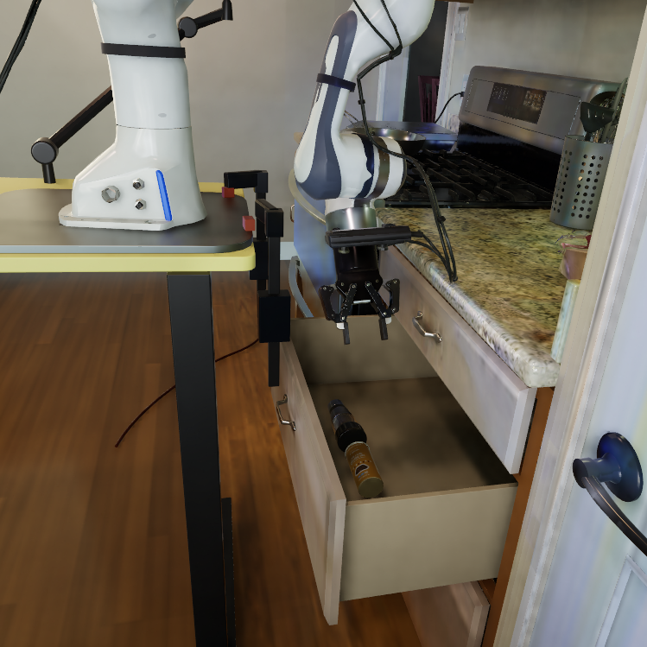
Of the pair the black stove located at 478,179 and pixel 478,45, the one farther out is pixel 478,45.
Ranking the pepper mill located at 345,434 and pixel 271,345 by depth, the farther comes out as the pepper mill located at 345,434.
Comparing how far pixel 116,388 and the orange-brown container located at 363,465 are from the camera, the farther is pixel 116,388.
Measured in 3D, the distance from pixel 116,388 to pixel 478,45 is 1863 mm.
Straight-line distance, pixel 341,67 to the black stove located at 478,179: 869 mm.
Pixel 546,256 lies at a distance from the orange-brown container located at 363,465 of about 509 mm.
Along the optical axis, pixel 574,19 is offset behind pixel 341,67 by 835 mm.
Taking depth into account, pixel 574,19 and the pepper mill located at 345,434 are 1345 mm apart.
